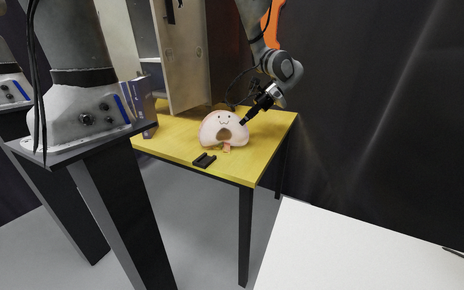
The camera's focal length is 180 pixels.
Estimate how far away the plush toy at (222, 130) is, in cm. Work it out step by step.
Real size ≈ 21.2 cm
Endpoints: (200, 124), (248, 139)
Size in the image = √((248 − 200)² + (139 − 124)²) = 50 px
Distance from the camera = focal length × real size ÷ size in the image = 180 × 21.2 ÷ 50 = 76.3 cm
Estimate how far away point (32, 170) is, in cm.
72.1
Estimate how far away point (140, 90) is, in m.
0.755
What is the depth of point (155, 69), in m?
1.178
